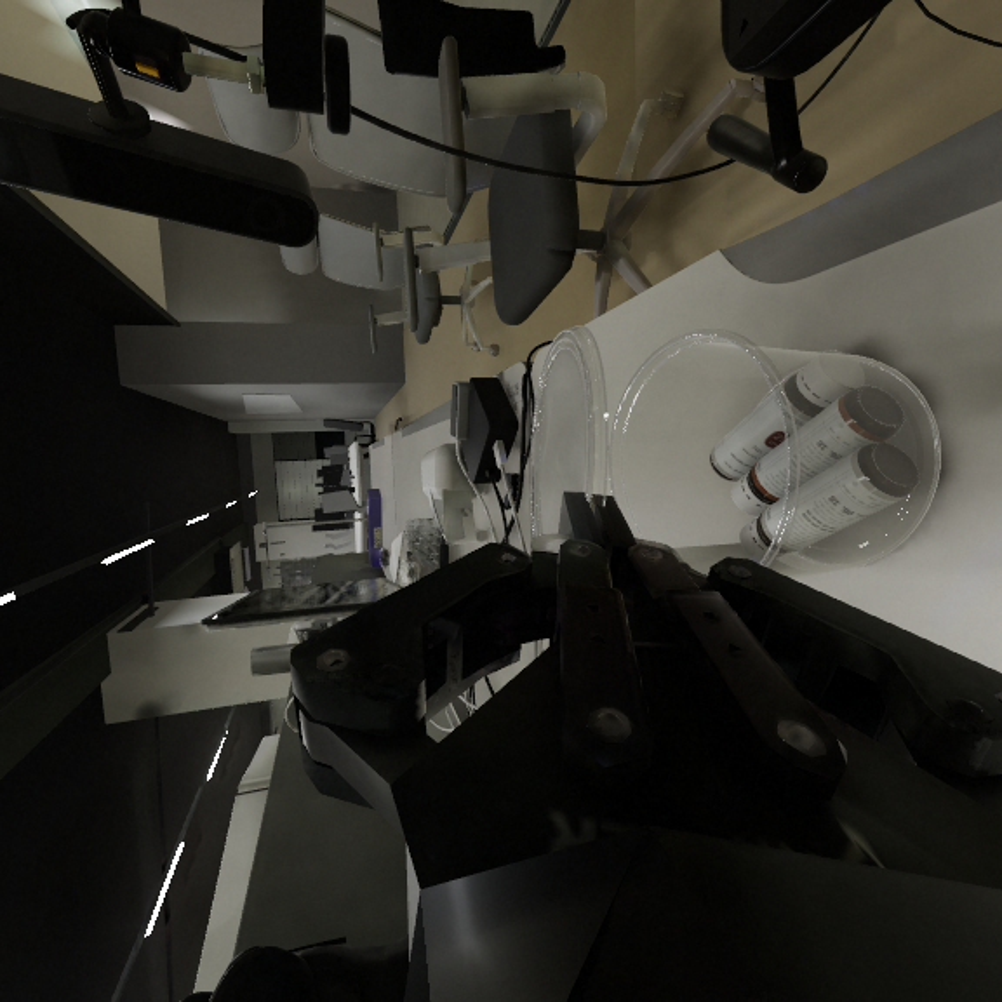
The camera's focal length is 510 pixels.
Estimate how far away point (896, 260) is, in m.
0.206
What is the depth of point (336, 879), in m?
0.823
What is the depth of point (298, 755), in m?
1.176
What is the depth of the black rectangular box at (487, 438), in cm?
68.5
